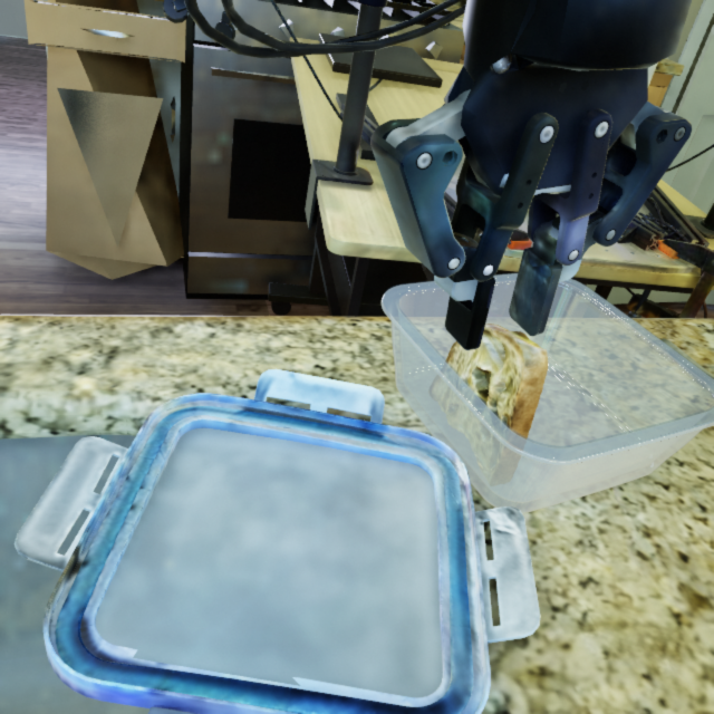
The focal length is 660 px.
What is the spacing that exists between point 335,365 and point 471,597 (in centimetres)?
18.8

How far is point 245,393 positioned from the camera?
1.313ft

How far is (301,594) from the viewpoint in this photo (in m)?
0.286

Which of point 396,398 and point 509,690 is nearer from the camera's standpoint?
point 509,690

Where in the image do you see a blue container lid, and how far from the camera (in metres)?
(209, 523), 0.312 metres

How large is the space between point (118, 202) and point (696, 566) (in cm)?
191.2

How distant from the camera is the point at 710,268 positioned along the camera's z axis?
88.3 cm

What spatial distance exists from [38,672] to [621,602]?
41.0 cm

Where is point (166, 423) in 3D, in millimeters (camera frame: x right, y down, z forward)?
(-103, 36, 356)

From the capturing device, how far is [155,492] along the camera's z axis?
0.323 metres

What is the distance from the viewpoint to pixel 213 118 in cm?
183.3

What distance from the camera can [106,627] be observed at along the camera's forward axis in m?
0.256

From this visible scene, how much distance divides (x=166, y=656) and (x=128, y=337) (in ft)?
0.752

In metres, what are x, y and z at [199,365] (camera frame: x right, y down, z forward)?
(-0.100, 0.005, 0.415)

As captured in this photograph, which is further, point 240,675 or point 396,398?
point 396,398

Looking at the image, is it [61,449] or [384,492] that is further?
[61,449]

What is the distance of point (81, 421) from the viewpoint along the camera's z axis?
37.8cm

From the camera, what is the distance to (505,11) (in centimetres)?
20.7
